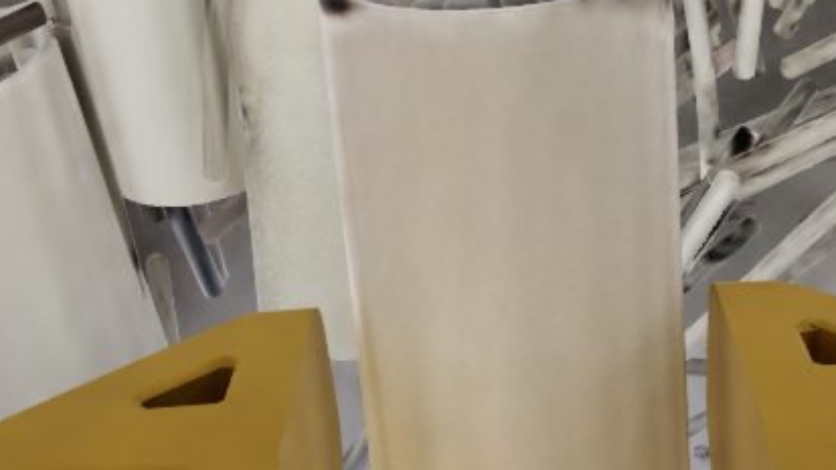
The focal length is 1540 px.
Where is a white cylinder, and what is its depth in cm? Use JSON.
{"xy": [482, 286], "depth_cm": 8.4}
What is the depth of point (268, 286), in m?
0.16
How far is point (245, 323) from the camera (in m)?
0.09
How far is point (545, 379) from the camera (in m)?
0.09
